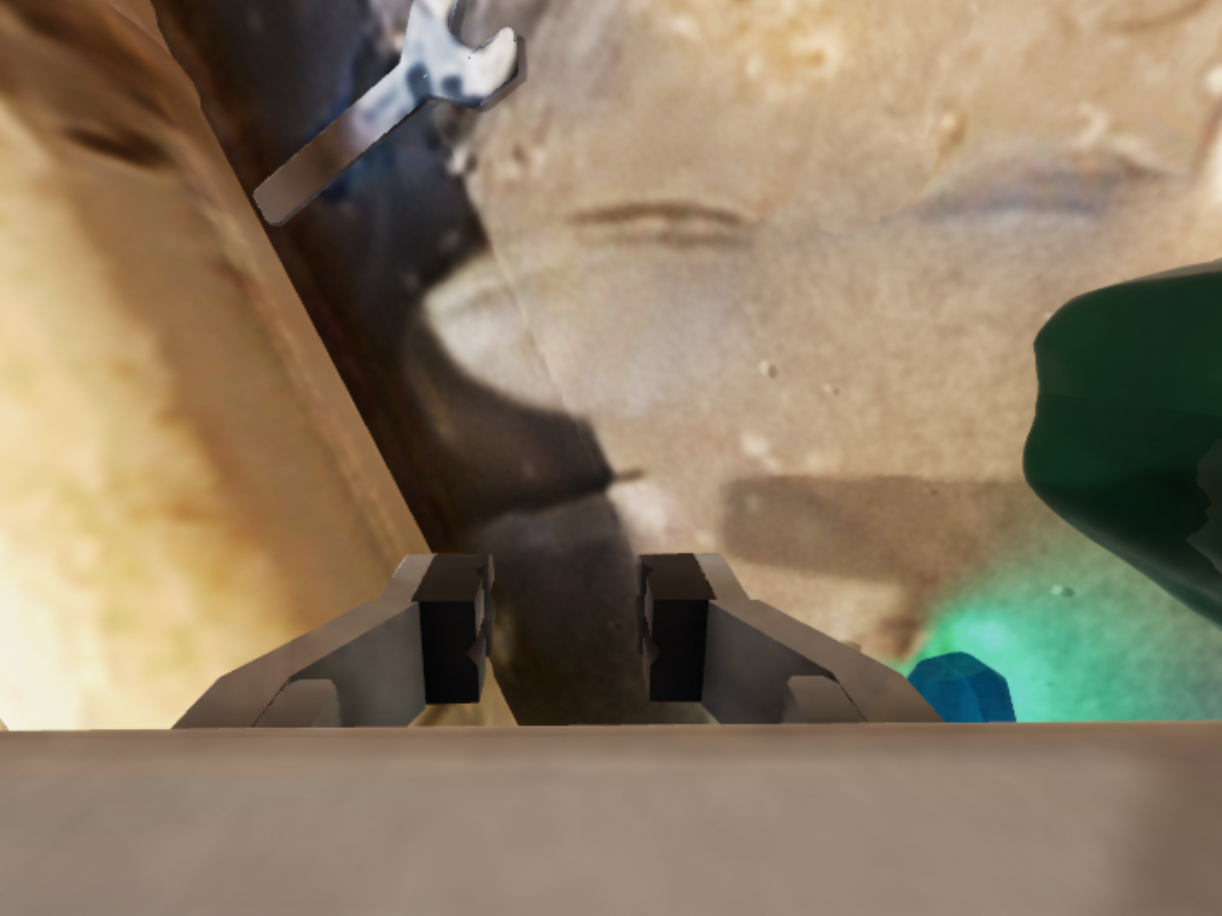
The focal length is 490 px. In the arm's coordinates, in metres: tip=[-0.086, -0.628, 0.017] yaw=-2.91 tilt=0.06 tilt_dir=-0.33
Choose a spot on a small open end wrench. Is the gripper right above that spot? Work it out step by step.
Small open end wrench: pixel (370, 123)
Going straight down, the gripper lands at: (580, 447)
Error right in the picture ≈ -0.074 m
Error up in the picture ≈ 0.118 m
Picture right, in the arm's axes = (cos(yaw), sin(yaw)) = (cos(-2.91), sin(-2.91)) = (-0.973, -0.230)
Picture up, in the arm's axes = (-sin(yaw), cos(yaw)) = (0.230, -0.973)
Move = error right × picture right + error up × picture up = -0.074 × (-0.973, -0.230) + 0.118 × (0.230, -0.973) = (0.099, -0.098) m
Goal = tip + move = (-0.086, -0.628) + (0.099, -0.098) = (0.013, -0.726) m
Distance to move = √(0.099² + (-0.098)²) = 0.139 m
Lined up (within 0.02 m)? 0.139 ≥ 0.02, so no
